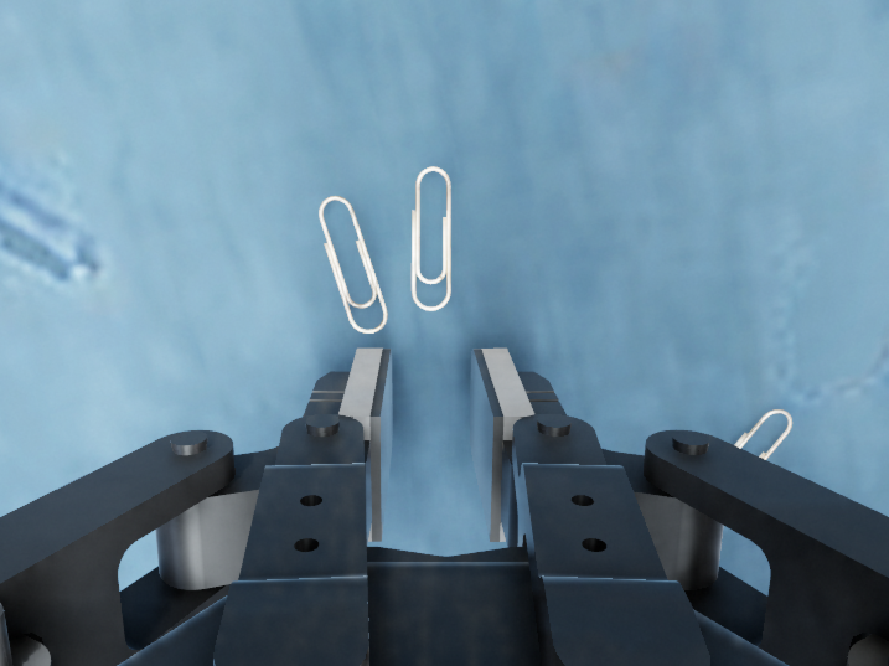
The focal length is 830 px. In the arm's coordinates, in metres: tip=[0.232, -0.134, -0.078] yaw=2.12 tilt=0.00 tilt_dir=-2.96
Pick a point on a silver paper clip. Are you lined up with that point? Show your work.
Silver paper clip: pixel (448, 253)
Spot straight below the gripper: (431, 392)
Gap right in the image: about 0.002 m
Gap up in the image: about 0.029 m
Image right, in the arm's axes = (cos(yaw), sin(yaw)) = (cos(2.12), sin(2.12)) = (-0.522, 0.853)
Image up, in the arm's axes = (-sin(yaw), cos(yaw)) = (-0.853, -0.522)
Move = gap right * image right + gap up * image up = 0.002 * (-0.522, 0.853) + 0.029 * (-0.853, -0.522) = (-0.026, -0.013) m
Target = tip + move = (0.232, -0.134) + (-0.026, -0.013) = (0.206, -0.147) m
Length of the move = sqrt((-0.026)^2 + (-0.013)^2) = 0.029 m
Lined up (within 0.02 m)? 0.029 >= 0.02, so no
